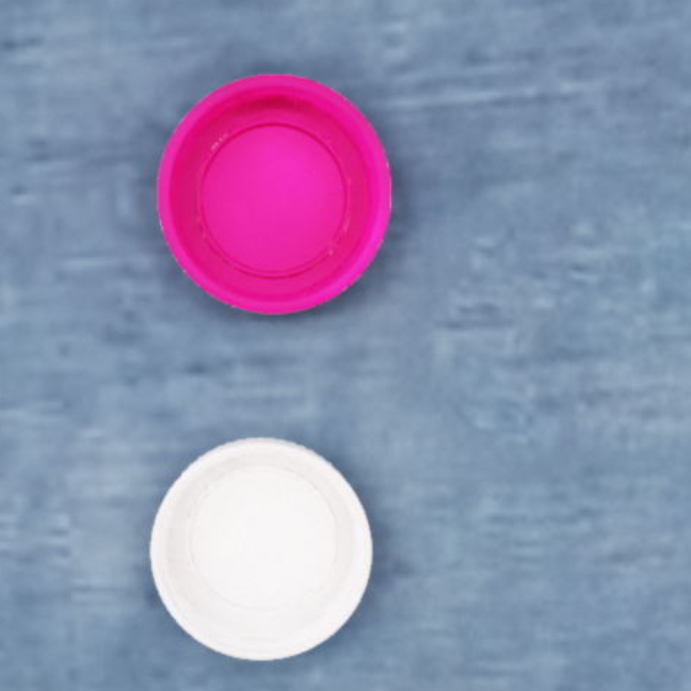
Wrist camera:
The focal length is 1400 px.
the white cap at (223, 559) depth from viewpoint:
213 mm
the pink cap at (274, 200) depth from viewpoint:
210 mm
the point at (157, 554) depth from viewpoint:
202 mm
